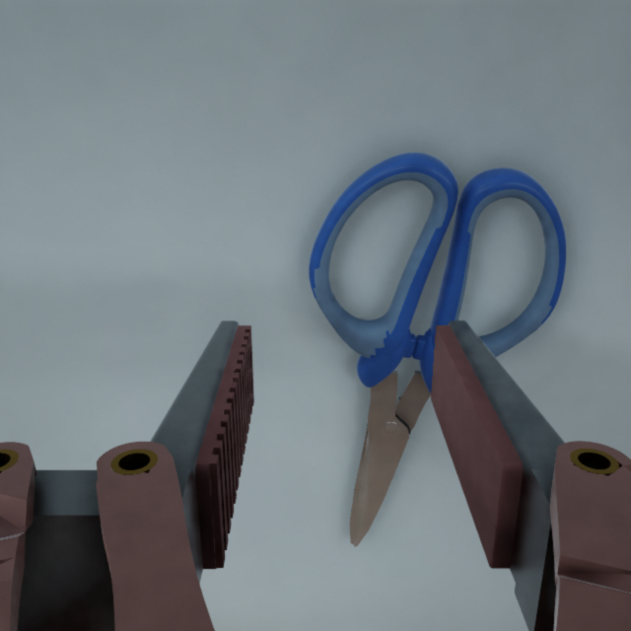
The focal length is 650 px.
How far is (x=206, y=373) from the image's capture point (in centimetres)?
12.1

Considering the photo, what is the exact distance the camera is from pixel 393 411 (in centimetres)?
21.2

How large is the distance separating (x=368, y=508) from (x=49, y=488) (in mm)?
167

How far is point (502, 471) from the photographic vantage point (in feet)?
0.312

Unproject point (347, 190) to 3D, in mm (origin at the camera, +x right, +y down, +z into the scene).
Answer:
(9, -33, 173)

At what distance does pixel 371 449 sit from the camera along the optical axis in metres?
0.222

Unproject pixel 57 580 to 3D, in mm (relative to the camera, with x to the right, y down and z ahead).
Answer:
(-34, 35, 86)

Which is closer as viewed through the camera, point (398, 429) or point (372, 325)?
point (372, 325)

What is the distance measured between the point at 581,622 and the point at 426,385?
0.145m

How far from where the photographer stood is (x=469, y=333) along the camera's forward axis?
0.140m

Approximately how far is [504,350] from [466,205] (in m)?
0.050

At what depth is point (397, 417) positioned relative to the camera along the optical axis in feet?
0.703

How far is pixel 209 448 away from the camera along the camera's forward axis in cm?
9.9

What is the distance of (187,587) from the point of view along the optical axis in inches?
2.53

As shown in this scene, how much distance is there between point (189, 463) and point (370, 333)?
4.21 inches

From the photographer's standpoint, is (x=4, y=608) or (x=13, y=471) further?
(x=13, y=471)
